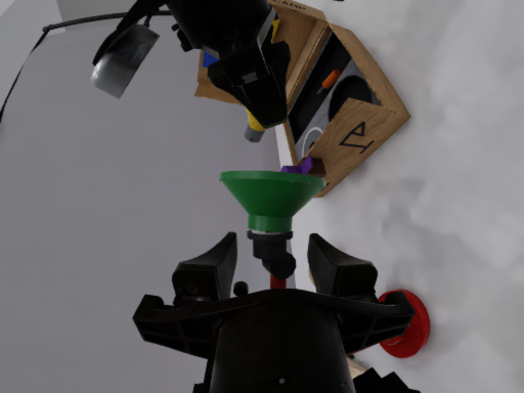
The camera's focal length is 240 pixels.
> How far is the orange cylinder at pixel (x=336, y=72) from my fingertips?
27.0 centimeters
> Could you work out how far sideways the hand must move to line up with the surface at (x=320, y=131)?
right: 8.0 centimeters
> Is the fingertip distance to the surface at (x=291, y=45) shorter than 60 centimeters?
yes
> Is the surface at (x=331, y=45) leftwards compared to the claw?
no
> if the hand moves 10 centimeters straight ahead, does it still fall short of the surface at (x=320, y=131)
yes
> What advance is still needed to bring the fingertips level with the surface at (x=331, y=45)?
20.6 centimeters
